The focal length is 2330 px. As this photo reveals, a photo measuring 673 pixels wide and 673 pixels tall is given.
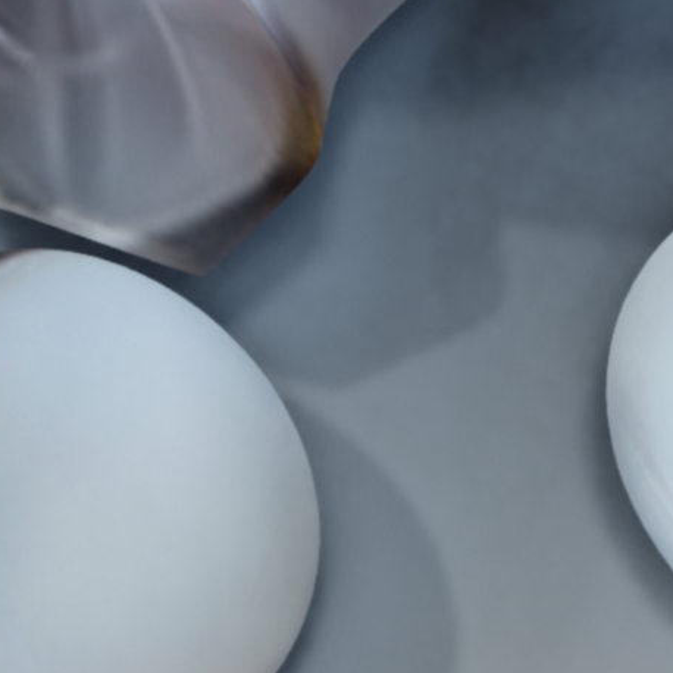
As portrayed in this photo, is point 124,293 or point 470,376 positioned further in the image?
point 470,376

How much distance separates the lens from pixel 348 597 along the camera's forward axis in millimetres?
261

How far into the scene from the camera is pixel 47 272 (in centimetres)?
23.5

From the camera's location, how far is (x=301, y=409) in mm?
269

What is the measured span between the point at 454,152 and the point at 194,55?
0.05 meters

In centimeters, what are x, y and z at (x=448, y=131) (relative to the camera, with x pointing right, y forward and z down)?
(1.4, 28.0, -2.5)

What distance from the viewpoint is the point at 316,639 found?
259 mm

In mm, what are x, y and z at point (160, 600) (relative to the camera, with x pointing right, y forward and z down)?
(-16, 219, 25)

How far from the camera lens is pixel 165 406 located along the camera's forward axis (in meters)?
0.22

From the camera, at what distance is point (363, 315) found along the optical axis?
0.27 meters

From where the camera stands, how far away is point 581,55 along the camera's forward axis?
28.2cm

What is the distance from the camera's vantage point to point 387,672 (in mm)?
257

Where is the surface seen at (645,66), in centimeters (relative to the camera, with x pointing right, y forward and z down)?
(3.7, 28.1, -3.3)

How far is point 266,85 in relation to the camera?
240 mm

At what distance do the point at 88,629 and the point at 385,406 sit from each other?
2.39 inches

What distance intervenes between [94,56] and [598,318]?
0.217 feet

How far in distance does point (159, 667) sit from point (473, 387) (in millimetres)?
62

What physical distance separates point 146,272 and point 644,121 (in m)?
0.06

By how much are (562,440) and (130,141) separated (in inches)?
2.36
